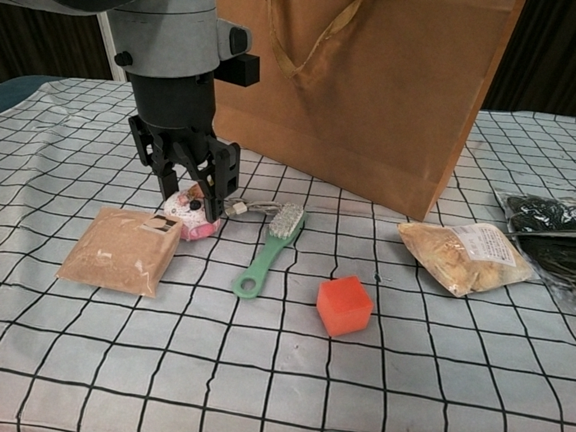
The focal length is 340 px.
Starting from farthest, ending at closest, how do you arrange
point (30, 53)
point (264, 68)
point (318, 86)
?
1. point (30, 53)
2. point (264, 68)
3. point (318, 86)

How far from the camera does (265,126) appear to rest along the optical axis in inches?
21.89

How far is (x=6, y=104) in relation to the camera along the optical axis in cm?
68.8

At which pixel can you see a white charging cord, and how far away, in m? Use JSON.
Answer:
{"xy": [233, 210], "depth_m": 0.447}

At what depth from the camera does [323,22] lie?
0.409m

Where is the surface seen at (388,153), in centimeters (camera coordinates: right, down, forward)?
(13.3, -8.2, 45.2)

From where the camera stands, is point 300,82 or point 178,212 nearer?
point 178,212

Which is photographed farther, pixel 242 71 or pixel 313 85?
pixel 313 85

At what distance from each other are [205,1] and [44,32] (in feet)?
3.460

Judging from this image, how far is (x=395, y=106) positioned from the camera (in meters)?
0.417

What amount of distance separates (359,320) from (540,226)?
0.966 feet

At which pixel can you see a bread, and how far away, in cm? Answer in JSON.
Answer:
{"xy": [495, 261], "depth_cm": 34.9}

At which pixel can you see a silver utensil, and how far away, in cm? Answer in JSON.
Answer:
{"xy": [540, 233], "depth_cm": 41.7}

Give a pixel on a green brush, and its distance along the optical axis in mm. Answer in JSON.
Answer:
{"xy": [291, 226], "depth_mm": 414}

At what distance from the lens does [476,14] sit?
33.6 centimetres

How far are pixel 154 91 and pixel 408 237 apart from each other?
0.304 metres

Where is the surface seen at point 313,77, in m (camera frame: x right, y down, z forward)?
(0.033, -0.185, 0.457)

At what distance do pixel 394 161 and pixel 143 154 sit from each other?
312mm

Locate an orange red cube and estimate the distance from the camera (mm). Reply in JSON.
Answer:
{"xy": [350, 304], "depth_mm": 306}

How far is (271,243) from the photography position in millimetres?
405

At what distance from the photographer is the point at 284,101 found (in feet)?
1.676

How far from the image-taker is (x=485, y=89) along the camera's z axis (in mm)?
441
